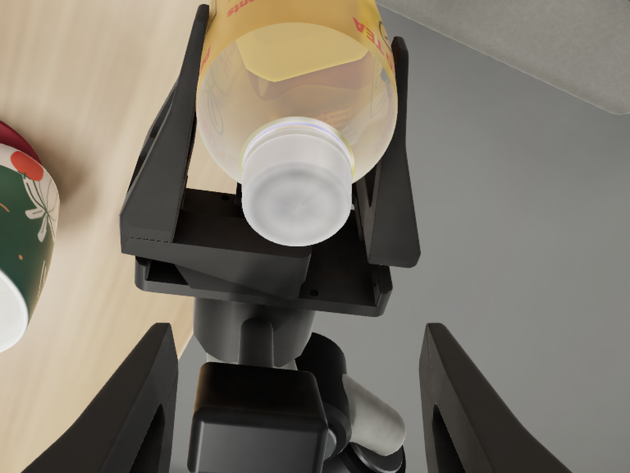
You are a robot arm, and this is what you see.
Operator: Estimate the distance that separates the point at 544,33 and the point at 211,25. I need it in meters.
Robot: 0.774
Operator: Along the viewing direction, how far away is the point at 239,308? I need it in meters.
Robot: 0.271
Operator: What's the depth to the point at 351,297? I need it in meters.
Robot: 0.267
